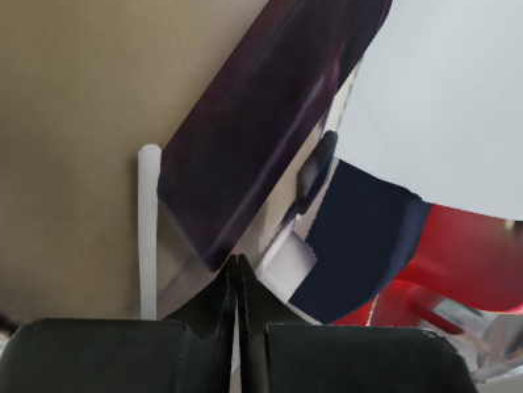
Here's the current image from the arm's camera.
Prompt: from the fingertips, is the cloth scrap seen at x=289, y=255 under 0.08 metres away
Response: No.

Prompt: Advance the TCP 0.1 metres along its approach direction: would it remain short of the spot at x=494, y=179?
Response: No.

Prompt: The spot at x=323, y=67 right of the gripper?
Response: Yes.

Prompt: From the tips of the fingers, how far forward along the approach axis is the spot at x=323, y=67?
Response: Looks like 0.038 metres.

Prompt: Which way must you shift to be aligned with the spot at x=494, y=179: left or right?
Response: right

